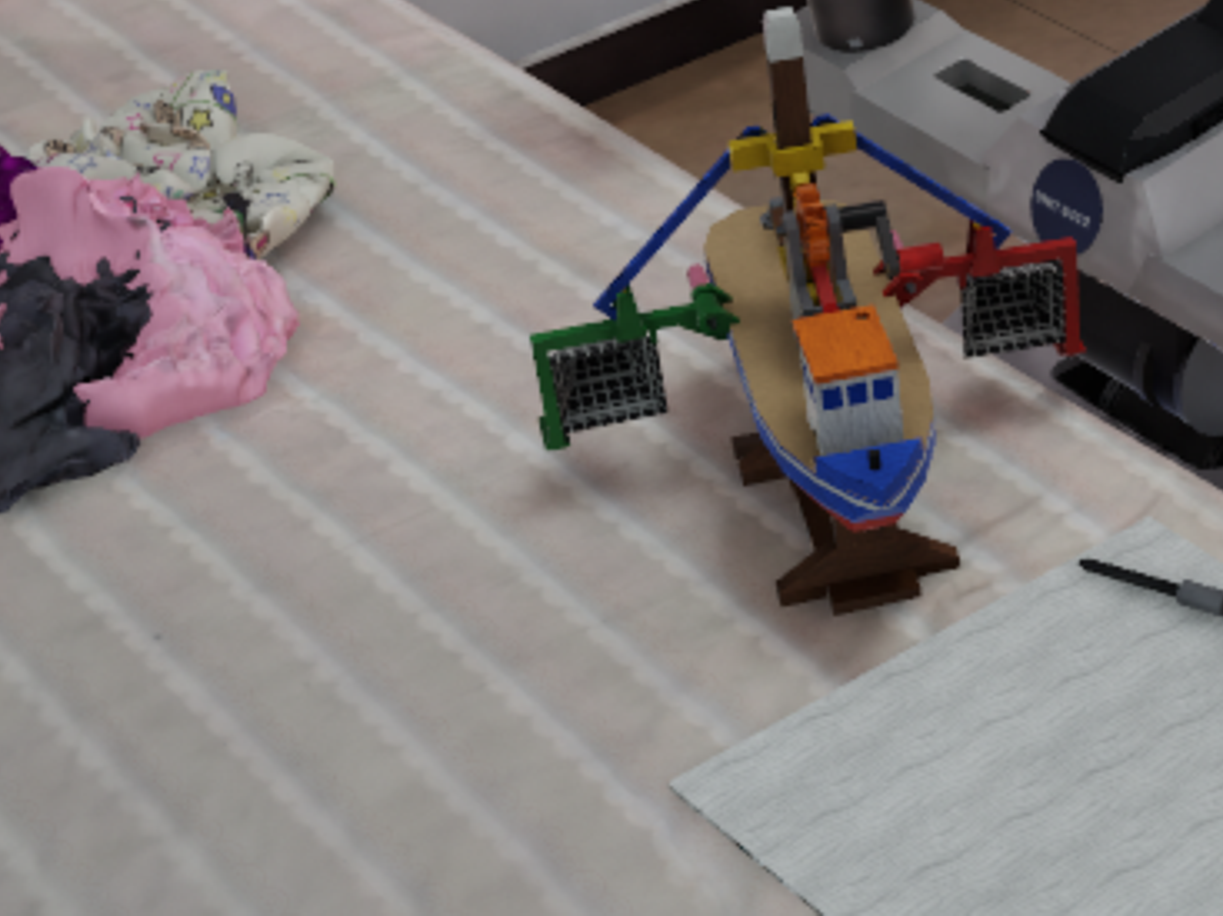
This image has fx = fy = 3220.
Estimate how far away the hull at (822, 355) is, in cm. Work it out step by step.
True size ≈ 26.8 cm
Edges: (787, 213), (885, 605)
Apparent size = √((885 − 787)² + (605 − 213)²) = 404 px
Depth = focal length × true size ÷ apparent size = 3220 × 26.8 ÷ 404 = 213.6 cm
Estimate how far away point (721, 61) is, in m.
3.679
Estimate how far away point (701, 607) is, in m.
2.159
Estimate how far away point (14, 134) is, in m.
2.793
